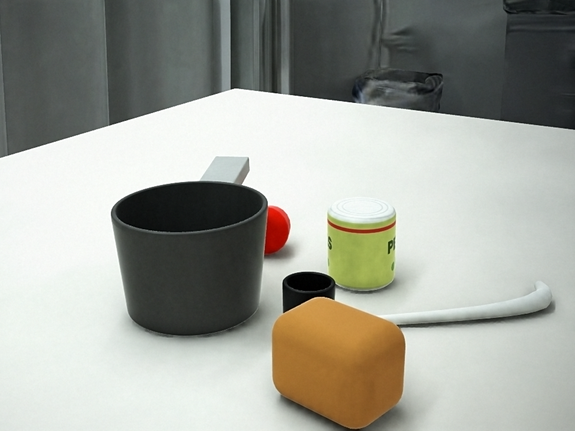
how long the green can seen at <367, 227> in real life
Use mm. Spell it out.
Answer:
sixty-four millimetres
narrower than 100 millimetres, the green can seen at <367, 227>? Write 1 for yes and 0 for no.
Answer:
1
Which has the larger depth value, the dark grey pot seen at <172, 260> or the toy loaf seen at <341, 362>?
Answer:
the dark grey pot
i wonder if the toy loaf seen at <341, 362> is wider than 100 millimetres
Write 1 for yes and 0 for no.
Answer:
0
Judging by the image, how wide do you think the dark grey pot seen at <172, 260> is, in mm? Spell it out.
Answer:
eighty-nine millimetres
